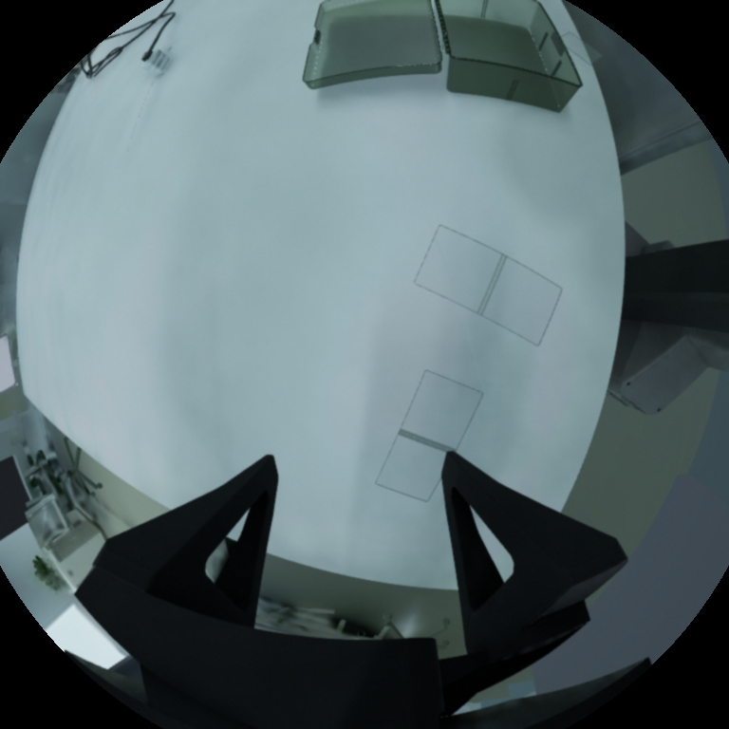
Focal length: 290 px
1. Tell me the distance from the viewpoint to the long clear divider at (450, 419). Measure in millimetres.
roughly 217 mm
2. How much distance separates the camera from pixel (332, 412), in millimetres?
roughly 235 mm
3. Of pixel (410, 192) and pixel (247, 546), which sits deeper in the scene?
pixel (410, 192)
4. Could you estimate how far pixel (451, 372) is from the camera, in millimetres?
roughly 214 mm
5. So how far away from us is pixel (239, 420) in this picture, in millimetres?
roughly 253 mm
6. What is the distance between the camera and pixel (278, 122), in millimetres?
roughly 193 mm
